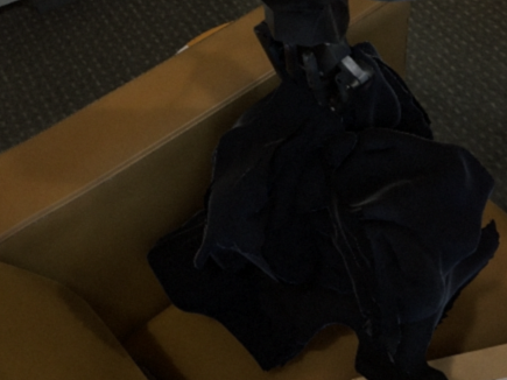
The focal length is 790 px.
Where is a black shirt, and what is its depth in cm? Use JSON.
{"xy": [384, 273], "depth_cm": 65.2}
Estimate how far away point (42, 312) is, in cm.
69.5
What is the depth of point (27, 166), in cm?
79.7
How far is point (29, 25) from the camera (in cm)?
203.7
